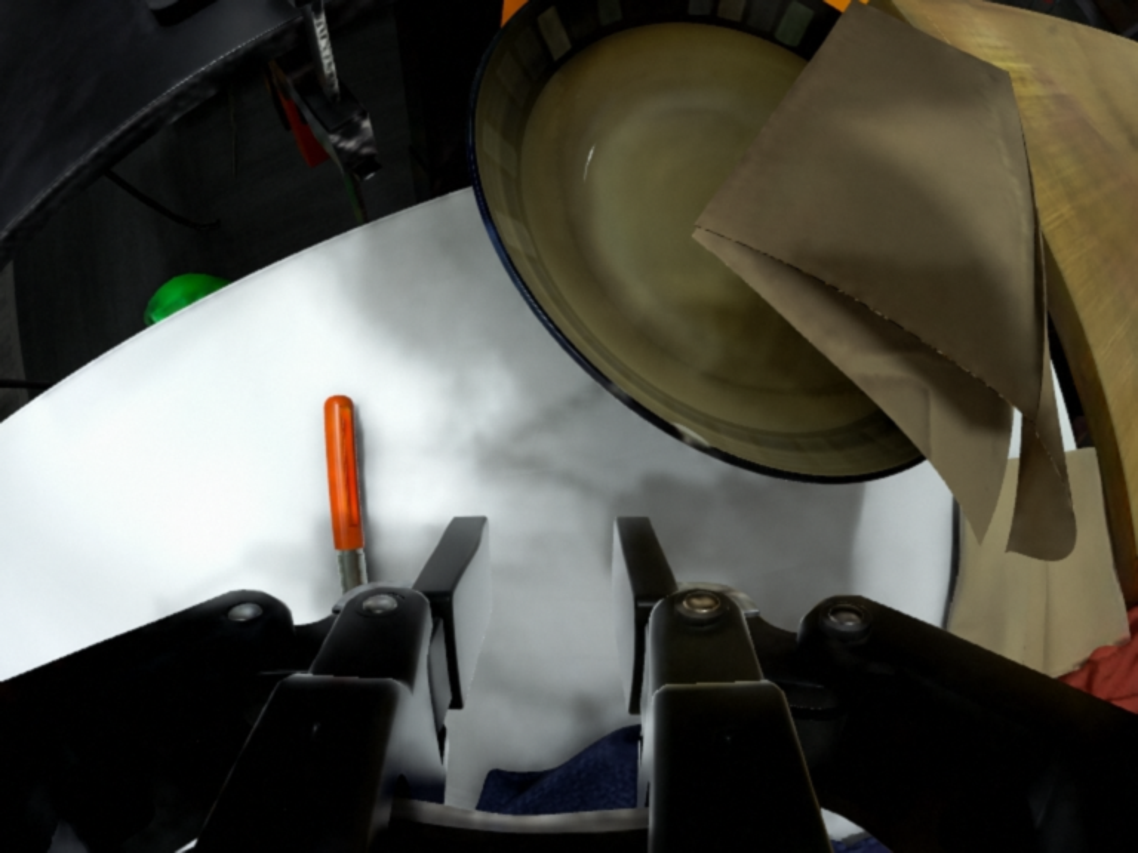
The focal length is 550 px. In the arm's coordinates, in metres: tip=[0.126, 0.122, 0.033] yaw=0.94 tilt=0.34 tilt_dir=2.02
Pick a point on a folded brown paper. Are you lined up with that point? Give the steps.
Folded brown paper: pixel (926, 203)
Where the gripper would land: (513, 525)
Error right in the picture ~ 0.108 m
Error up in the picture ~ 0.094 m
Picture right, in the arm's axes = (cos(yaw), sin(yaw)) = (cos(0.94), sin(0.94)) = (0.590, 0.808)
Picture up, in the arm's axes = (-sin(yaw), cos(yaw)) = (-0.808, 0.590)
Move = error right * picture right + error up * picture up = 0.108 * (0.590, 0.808) + 0.094 * (-0.808, 0.590) = (-0.012, 0.143) m
New position = tip + move = (0.126, 0.122) + (-0.012, 0.143) = (0.114, 0.265) m
Distance to move = sqrt((-0.012)**2 + 0.143**2) = 0.144 m
Lined up (within 0.02 m)? 0.144 >= 0.02, so no
